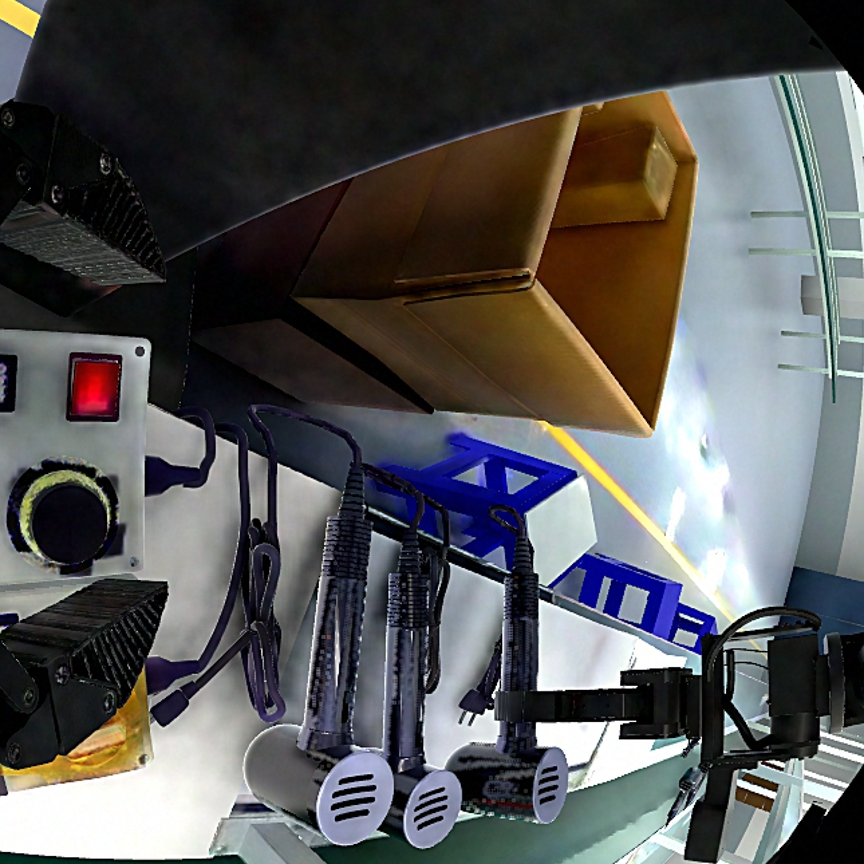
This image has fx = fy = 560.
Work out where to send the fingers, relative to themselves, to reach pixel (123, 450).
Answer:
3.7 centimeters left, then 0.8 centimeters down, then 4.5 centimeters forward
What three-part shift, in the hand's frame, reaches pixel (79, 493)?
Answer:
4.2 centimeters left, then 2.5 centimeters down, then 1.5 centimeters forward
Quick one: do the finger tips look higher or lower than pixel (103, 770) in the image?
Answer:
higher
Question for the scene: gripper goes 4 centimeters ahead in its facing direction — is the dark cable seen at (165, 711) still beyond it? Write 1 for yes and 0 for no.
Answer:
1
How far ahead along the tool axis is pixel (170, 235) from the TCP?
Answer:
11.8 centimeters
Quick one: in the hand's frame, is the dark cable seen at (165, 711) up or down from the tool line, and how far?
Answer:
16.9 centimeters down
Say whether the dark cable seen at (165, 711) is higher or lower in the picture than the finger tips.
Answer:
lower
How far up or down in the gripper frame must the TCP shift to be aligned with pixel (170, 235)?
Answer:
11.9 centimeters up
